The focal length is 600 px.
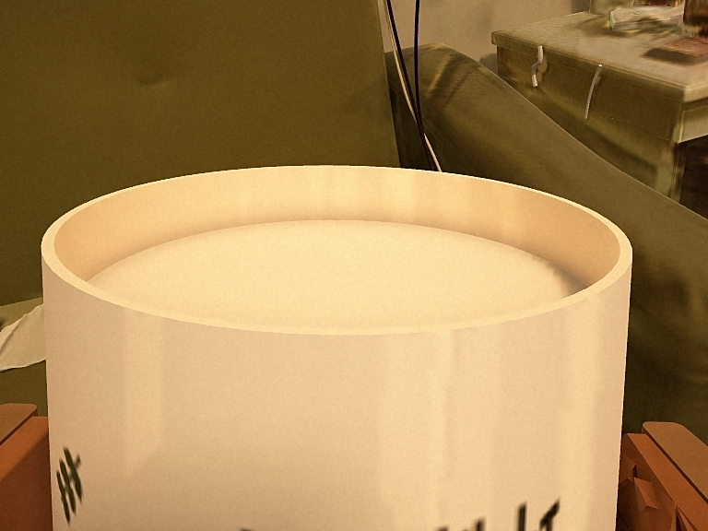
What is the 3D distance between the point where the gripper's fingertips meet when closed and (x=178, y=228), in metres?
0.035

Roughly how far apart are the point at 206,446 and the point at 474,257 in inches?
1.66

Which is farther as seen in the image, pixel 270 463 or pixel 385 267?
pixel 385 267

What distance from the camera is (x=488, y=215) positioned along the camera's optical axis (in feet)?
0.247

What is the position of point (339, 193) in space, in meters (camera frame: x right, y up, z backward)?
(-0.002, 0.010, -0.082)

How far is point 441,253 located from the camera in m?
0.071

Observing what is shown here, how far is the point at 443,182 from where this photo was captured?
7.8 centimetres

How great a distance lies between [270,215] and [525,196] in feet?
0.109

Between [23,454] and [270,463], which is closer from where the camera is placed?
[270,463]

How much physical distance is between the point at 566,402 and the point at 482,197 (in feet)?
0.129

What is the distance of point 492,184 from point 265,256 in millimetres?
29

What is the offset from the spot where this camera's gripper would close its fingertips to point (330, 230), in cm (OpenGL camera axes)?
(-0.1, 2.7, -1.5)

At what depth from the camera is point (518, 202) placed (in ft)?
0.233

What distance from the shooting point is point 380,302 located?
57mm

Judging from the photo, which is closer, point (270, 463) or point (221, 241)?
point (270, 463)

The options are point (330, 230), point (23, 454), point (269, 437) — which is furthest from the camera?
point (330, 230)

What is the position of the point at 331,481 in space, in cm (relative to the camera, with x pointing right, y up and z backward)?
(-0.1, -1.3, -3.5)

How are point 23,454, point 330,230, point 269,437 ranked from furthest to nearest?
point 330,230
point 23,454
point 269,437

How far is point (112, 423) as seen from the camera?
39 mm

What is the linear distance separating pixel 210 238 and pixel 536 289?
39 mm

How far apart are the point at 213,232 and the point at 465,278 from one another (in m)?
0.033

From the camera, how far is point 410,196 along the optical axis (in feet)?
0.264

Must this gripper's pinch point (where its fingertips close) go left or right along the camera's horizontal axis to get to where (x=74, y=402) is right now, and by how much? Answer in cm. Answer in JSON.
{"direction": "left", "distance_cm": 1.8}

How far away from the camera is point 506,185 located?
72mm

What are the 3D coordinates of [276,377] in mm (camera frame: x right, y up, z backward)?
(-4, -6, -34)

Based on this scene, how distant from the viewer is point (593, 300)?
0.040 meters
